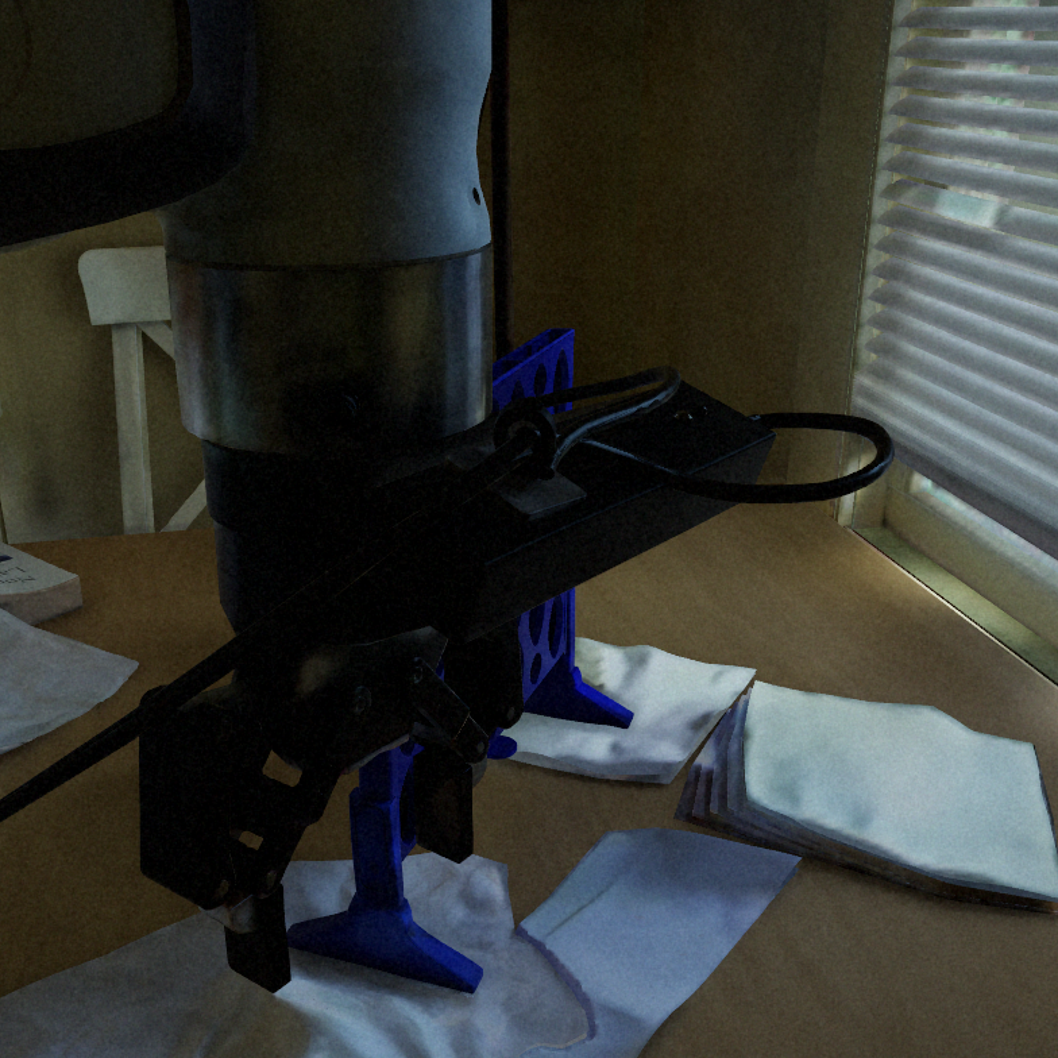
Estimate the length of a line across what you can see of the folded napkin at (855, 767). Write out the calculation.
True span ≈ 17.4 cm
Endpoints: (745, 726), (1056, 844)
Span in the image = √((1056 - 745)² + (844 - 726)²) = 333 px
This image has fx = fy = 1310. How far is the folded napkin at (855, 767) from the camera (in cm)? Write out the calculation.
Distance = focal length × true span / span in the image = 1310 × 17.4 / 333 = 68.5 cm
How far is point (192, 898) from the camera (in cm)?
36.3
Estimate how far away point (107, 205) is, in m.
0.296
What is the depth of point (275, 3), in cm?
29.0
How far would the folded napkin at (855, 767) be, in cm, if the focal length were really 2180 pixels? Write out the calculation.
Distance = focal length × true span / span in the image = 2180 × 17.4 / 333 = 113.9 cm
